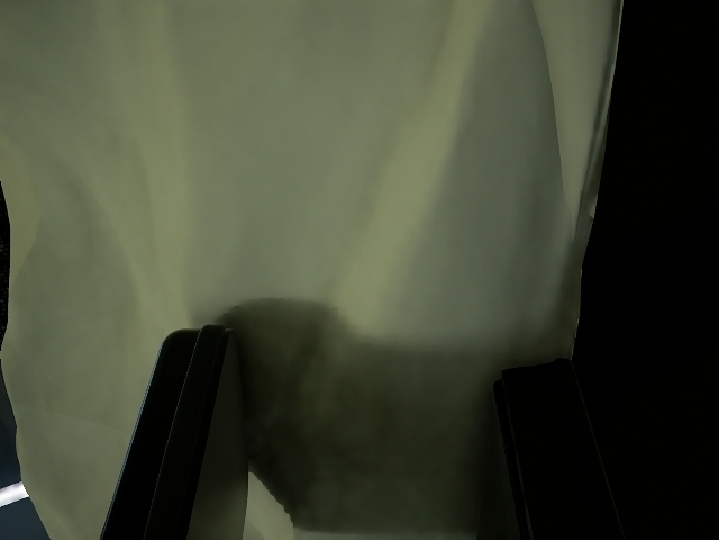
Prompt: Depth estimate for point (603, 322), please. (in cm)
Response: 14.5 cm

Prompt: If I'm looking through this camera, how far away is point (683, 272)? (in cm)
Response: 13.3 cm

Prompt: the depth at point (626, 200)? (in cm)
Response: 13.5 cm

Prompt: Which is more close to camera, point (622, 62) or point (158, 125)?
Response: point (158, 125)

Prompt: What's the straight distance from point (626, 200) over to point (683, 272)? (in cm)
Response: 1.4 cm

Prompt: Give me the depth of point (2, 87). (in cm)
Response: 10.1 cm

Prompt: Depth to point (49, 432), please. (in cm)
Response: 12.5 cm

